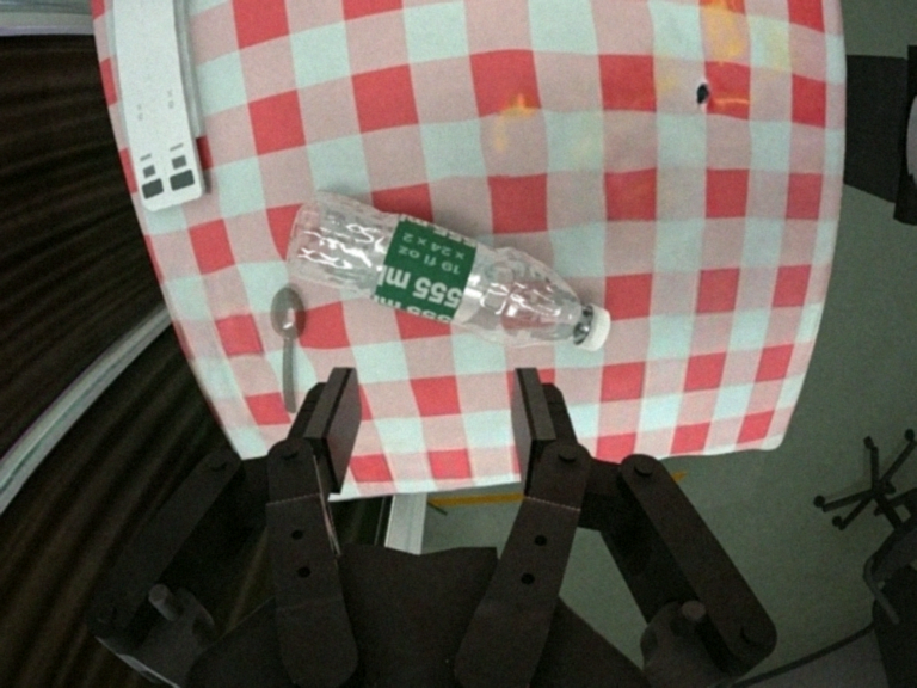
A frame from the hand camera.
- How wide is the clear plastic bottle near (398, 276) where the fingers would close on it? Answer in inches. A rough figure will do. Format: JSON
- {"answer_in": 2}
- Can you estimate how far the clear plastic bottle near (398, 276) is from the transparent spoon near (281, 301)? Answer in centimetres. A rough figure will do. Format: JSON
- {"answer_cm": 13}
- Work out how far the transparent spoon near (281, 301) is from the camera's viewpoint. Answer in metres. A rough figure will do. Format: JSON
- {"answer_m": 0.33}
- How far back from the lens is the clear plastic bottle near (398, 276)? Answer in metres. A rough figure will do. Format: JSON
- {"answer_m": 0.26}
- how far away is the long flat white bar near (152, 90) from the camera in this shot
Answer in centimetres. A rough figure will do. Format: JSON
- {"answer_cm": 23}
